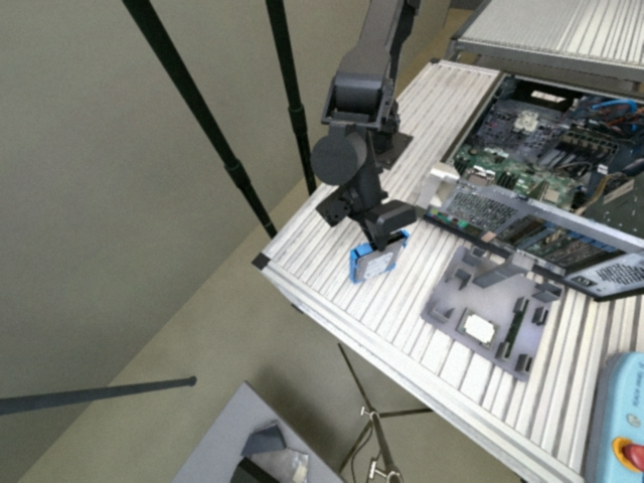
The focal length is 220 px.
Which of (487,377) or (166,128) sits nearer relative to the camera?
(487,377)

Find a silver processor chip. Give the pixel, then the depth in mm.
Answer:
[472, 325], 453 mm

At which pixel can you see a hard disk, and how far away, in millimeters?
(369, 259), 408 millimeters

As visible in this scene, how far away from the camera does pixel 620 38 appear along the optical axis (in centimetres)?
91.2

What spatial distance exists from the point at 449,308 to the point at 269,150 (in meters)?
1.14

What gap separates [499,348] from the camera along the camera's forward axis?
1.431 feet

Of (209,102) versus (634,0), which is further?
(634,0)

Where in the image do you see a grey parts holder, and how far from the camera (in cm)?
(489,300), 48.5 cm

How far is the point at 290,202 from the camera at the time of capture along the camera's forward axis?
1.52 meters

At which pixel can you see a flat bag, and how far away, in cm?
[288, 463], 61.5 cm

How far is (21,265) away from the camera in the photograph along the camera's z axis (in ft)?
2.09

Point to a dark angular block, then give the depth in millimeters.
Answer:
[269, 435], 626 millimeters

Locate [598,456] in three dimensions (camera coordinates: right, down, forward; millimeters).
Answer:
(444, 346, 349)

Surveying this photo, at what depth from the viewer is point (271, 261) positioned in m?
0.59

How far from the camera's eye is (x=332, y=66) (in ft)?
4.28

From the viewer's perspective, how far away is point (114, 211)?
760 millimetres

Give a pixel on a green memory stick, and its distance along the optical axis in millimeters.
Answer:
(514, 332), 433 millimeters

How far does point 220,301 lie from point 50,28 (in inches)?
43.87

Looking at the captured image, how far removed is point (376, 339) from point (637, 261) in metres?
0.47

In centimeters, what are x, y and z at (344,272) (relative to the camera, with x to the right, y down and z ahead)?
(5.8, 7.9, 55.6)

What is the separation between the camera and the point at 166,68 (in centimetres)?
32.0

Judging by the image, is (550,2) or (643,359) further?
(550,2)

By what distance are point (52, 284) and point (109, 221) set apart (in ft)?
0.85
